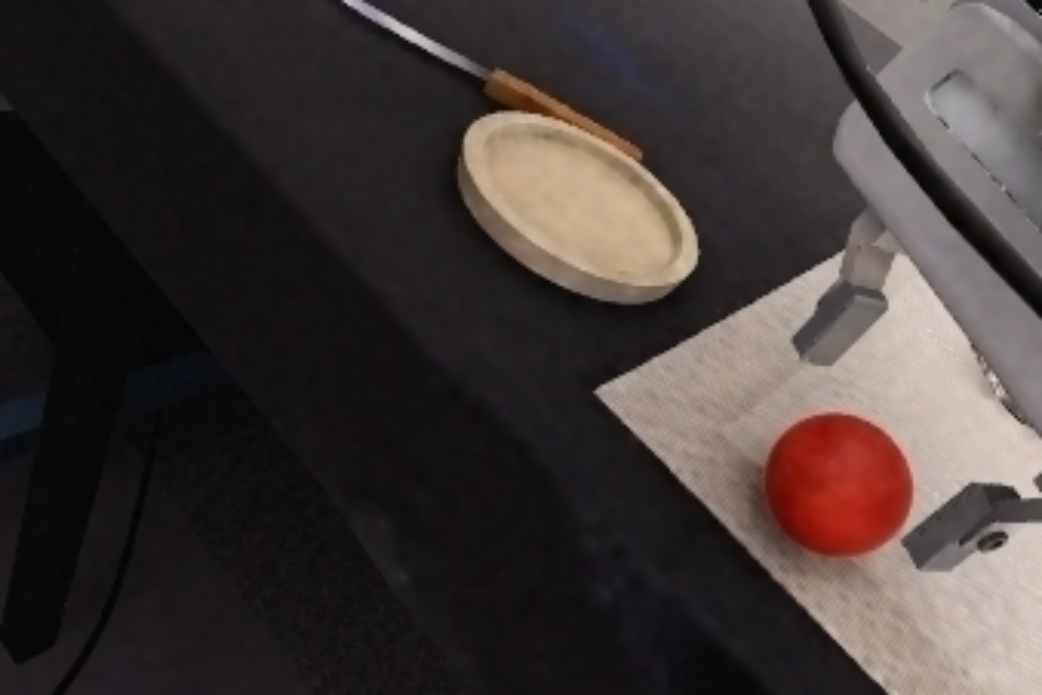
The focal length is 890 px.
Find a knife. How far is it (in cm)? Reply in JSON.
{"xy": [533, 103], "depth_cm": 49.4}
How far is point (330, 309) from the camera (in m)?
0.352
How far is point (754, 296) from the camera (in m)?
0.475
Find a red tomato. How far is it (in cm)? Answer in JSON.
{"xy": [822, 496], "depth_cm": 31.2}
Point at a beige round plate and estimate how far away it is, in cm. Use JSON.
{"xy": [548, 170], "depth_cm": 45.1}
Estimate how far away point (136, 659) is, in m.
0.983
